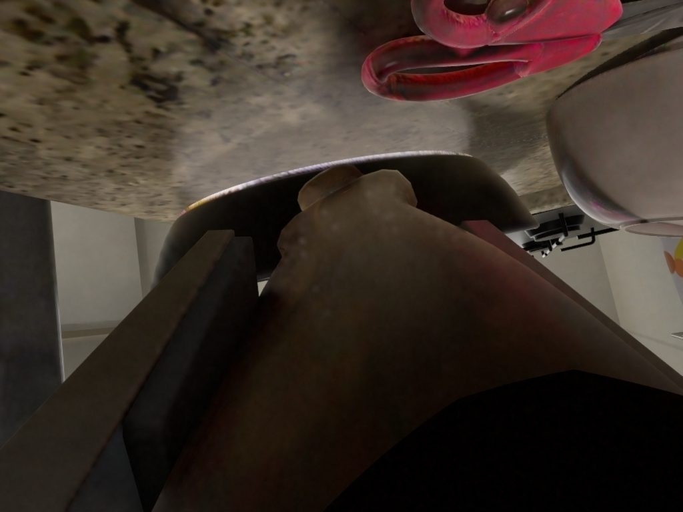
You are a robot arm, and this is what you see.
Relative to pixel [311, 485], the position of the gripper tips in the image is higher.
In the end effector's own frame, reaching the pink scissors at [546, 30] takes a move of 7 cm right, 5 cm up and 9 cm forward.
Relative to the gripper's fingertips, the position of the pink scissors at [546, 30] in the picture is higher.
